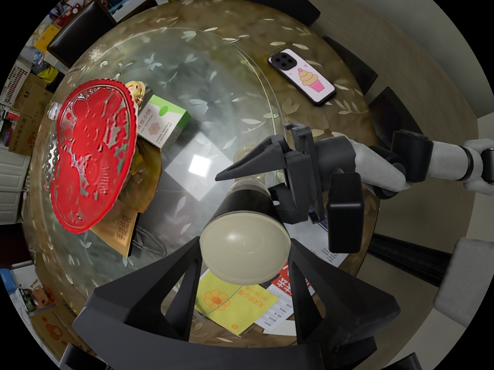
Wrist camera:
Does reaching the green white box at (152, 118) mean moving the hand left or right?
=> left
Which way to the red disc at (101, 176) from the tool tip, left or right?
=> left
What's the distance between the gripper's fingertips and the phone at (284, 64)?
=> 41.1 cm
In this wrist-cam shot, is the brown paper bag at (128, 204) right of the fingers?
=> no
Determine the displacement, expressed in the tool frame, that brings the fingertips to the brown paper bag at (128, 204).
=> 24.7 cm left / 8.4 cm down / 18.7 cm forward
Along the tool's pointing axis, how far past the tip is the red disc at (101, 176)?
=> 13.6 cm
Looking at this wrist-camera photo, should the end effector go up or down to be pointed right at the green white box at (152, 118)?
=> up
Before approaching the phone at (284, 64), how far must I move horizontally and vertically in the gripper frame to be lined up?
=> 8.4 cm right / 19.9 cm up
